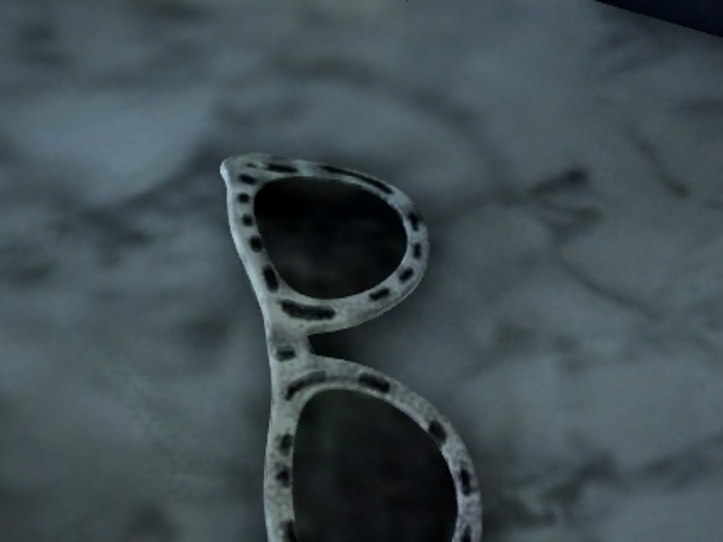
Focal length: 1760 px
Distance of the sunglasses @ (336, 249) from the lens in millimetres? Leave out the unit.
383

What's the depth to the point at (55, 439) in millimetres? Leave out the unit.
378

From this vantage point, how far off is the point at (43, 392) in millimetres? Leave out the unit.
386

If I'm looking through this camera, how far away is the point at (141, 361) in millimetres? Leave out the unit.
389

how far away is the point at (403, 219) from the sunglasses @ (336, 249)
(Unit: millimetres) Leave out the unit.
22

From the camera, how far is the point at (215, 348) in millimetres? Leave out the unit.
391

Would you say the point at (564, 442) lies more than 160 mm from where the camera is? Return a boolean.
True

